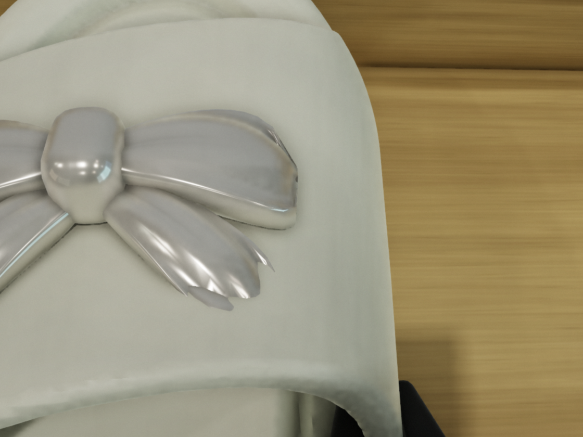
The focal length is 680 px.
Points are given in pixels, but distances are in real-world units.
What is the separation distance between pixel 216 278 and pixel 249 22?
6.0 centimetres

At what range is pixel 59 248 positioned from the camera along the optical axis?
87mm

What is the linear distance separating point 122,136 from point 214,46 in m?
0.036

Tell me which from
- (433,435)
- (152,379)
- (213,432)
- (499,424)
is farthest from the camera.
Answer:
(499,424)

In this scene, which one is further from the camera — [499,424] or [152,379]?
[499,424]

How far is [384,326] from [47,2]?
100mm

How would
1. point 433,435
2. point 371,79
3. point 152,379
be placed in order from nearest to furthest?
point 152,379 < point 433,435 < point 371,79

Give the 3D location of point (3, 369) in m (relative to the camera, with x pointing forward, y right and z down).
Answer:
(0.075, -0.032, 0.017)

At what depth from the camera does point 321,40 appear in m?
0.130

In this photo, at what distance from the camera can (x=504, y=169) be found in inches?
8.79

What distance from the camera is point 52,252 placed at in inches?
3.40

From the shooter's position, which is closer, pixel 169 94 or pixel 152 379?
pixel 152 379

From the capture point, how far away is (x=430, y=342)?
0.198 meters

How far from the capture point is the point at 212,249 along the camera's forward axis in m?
0.083

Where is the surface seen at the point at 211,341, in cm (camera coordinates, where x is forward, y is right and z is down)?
(7.7, -0.9, 1.4)

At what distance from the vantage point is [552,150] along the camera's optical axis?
0.747 feet

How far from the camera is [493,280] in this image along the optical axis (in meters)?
0.207

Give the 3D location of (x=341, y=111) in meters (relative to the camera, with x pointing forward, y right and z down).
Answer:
(0.120, 0.009, -0.019)

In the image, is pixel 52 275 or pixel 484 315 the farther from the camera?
pixel 484 315

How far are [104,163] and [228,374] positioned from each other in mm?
30

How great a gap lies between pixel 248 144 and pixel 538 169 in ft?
0.521

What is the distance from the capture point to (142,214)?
8.4 cm

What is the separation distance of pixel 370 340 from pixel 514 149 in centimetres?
15.5
